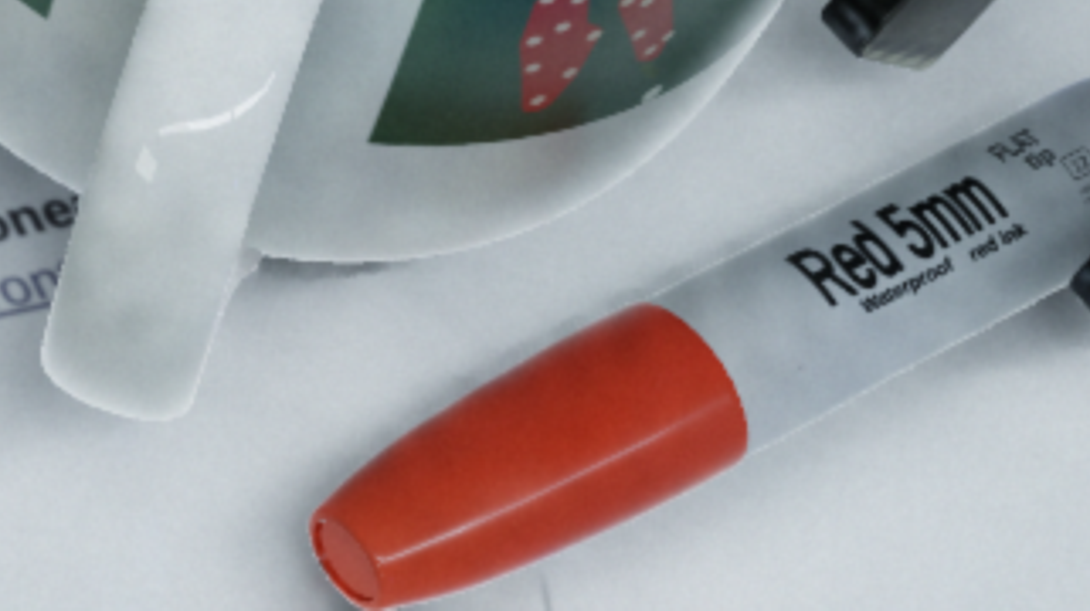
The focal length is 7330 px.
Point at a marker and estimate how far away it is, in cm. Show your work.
Pixel: (789, 300)
Endpoints: (920, 159), (1001, 320)
Size in pixels = √((1001 − 920)² + (320 − 159)²) = 180 px
Real size ≈ 2.1 cm
Depth = focal length × real size / size in pixels = 7330 × 2.1 / 180 = 85.5 cm
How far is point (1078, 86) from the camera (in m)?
0.860
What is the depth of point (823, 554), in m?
0.823
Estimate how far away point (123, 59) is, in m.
0.776
